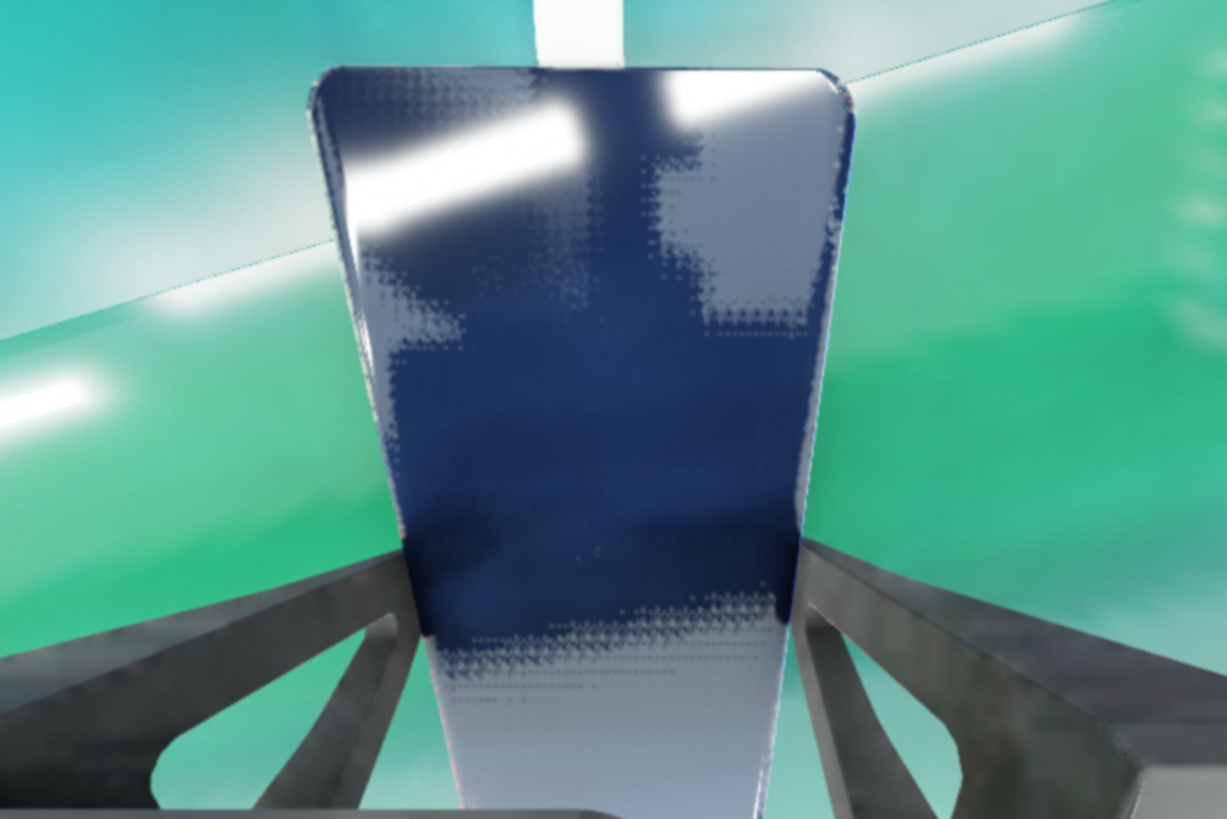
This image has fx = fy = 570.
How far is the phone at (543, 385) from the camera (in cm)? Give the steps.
Actual size ≈ 7.3 cm
Endpoints: (361, 361), (816, 422)
Size in pixels = √((816 − 361)² + (422 − 361)²) = 459 px
Distance = focal length × actual size ÷ size in pixels = 570 × 7.3 ÷ 459 = 9.1 cm
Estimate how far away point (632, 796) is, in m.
0.133
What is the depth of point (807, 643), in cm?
10.0
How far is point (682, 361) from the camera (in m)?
0.088
